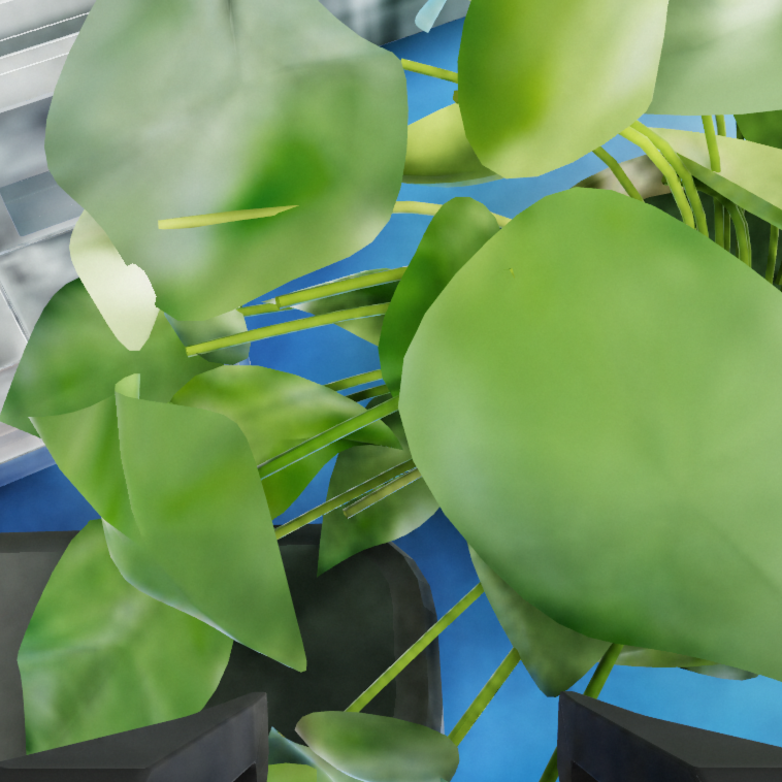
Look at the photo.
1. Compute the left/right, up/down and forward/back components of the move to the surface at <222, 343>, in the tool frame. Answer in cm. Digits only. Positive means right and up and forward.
[-4.2, 5.9, 6.5]
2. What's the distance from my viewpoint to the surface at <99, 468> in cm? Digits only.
20.3
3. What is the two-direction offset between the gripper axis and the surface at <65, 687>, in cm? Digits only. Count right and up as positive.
[-9.3, -4.0]
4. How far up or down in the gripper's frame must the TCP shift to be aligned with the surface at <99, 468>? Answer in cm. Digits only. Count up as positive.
4.0
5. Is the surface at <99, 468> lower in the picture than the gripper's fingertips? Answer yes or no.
No
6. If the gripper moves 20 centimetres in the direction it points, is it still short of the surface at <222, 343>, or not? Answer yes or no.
No
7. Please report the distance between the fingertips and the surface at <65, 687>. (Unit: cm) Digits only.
13.6
